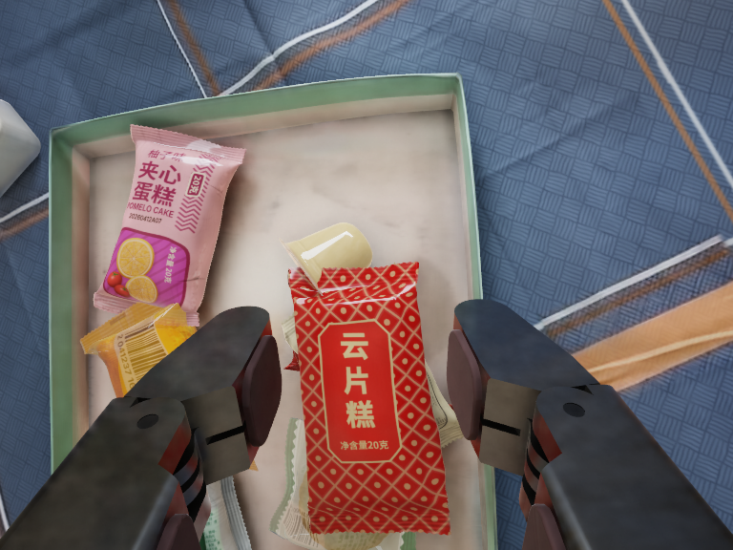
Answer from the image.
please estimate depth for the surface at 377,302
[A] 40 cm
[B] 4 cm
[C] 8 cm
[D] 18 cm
[D]
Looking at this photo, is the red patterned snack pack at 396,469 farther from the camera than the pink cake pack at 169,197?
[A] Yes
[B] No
[B]
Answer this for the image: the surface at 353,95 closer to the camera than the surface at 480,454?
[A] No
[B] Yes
[A]
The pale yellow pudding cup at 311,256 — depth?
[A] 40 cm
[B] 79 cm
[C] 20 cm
[C]
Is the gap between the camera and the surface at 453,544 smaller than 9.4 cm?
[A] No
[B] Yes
[A]
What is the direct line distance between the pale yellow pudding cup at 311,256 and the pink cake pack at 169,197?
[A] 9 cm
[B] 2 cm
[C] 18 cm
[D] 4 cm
[A]
